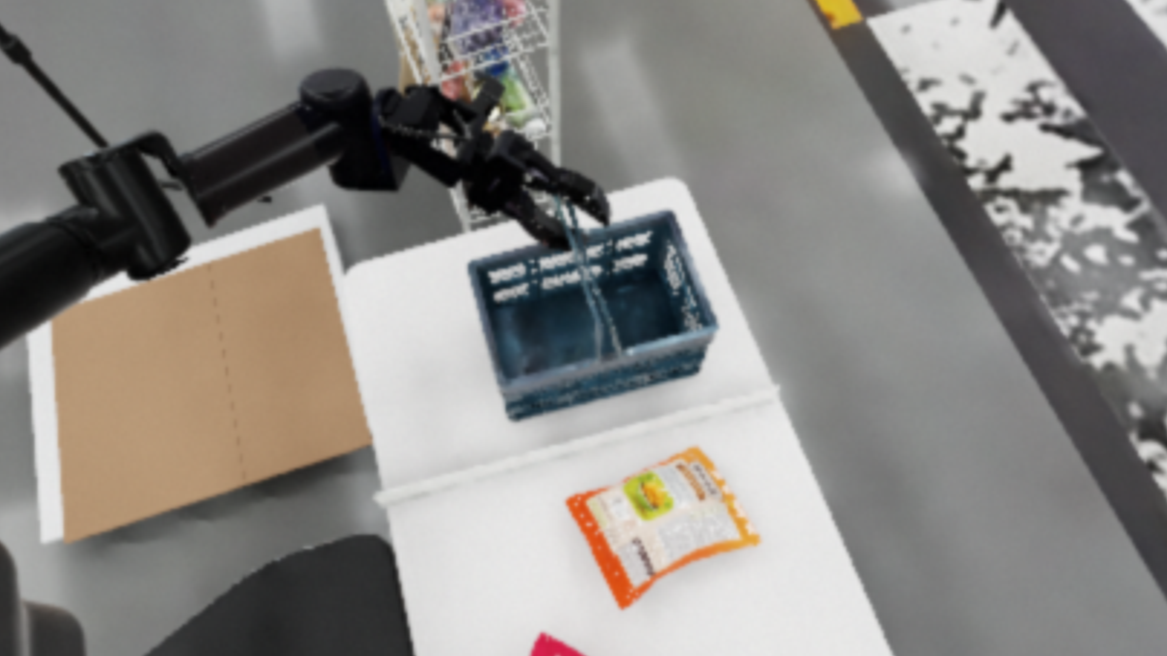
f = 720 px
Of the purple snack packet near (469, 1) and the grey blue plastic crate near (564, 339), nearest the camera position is the grey blue plastic crate.
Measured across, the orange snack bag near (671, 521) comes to 0.136m.
